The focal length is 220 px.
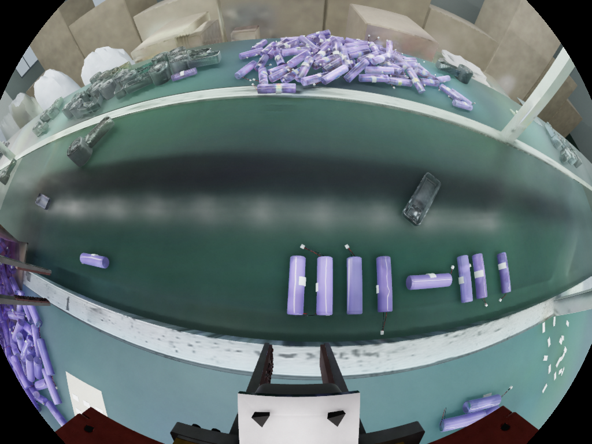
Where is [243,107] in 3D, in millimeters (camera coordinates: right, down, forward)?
(-100, -216, 371)

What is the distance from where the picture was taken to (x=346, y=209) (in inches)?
11.46

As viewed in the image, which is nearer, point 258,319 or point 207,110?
point 258,319

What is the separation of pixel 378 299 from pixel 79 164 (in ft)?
2.105

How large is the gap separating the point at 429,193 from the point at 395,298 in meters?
0.171

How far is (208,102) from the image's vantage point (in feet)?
1.252

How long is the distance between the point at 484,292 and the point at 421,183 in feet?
0.640

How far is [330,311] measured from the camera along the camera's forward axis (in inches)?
8.89

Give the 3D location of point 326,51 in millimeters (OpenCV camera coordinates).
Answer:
(70, -393, 398)

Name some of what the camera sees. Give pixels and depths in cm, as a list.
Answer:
- stickered purple cylinder [387, 288]: 23.3 cm

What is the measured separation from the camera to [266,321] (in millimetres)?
236

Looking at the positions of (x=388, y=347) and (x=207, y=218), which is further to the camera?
(x=207, y=218)

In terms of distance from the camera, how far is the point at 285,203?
0.963 ft

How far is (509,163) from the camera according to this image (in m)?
0.347

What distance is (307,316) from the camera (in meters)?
0.239

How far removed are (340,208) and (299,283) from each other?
0.117 meters

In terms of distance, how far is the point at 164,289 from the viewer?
24.6 centimetres

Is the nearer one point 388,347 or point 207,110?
point 388,347
